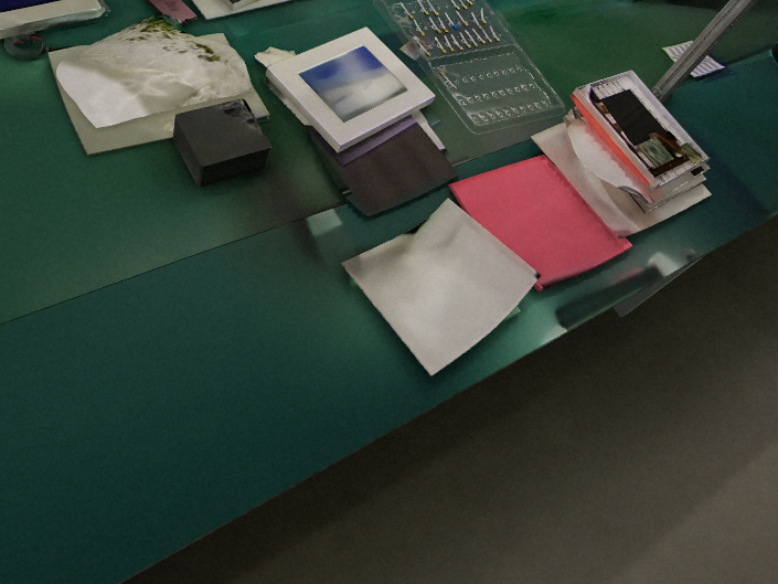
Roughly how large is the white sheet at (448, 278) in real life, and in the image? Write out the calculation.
True size ≈ 25.9 cm
Edge pixels: (409, 230), (491, 331)
Apparent size = √((491 - 409)² + (331 - 230)²) = 130 px
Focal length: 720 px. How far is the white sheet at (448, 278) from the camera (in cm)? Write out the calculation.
Depth = focal length · true size / apparent size = 720 · 25.9 / 130 = 143.4 cm
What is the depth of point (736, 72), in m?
2.206
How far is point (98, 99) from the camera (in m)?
1.409
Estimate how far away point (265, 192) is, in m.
1.445
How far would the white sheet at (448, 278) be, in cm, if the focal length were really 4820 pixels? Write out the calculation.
Depth = focal length · true size / apparent size = 4820 · 25.9 / 130 = 960.3 cm
